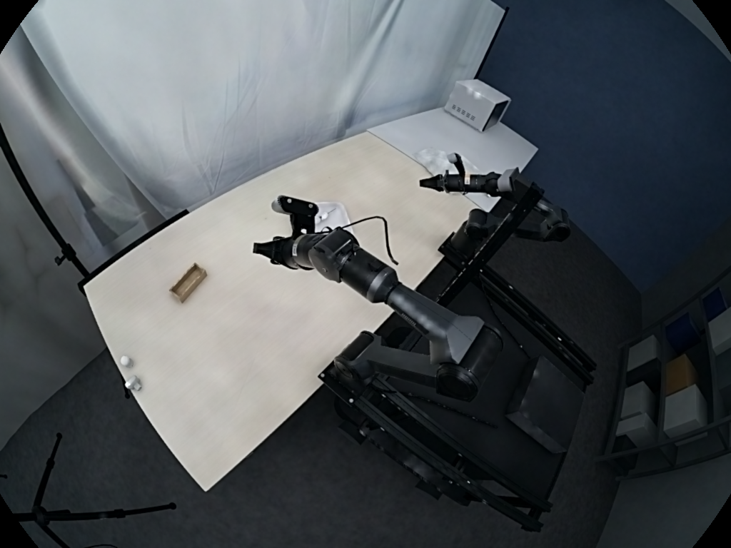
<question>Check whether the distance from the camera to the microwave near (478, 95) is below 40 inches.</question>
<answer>no</answer>
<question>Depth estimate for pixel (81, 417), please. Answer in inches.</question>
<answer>35.2 inches</answer>
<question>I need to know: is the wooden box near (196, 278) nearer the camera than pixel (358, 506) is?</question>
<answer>yes</answer>
